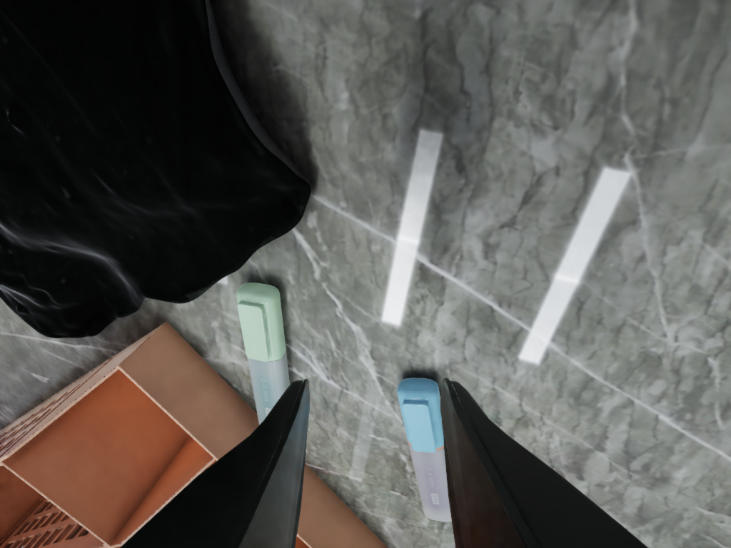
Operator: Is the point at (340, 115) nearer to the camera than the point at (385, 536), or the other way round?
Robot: the point at (340, 115)
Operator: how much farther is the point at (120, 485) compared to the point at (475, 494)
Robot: approx. 16.6 cm
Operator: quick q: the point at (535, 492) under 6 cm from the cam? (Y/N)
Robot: N
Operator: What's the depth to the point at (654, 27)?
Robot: approx. 13.9 cm
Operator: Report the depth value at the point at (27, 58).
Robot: approx. 17.1 cm
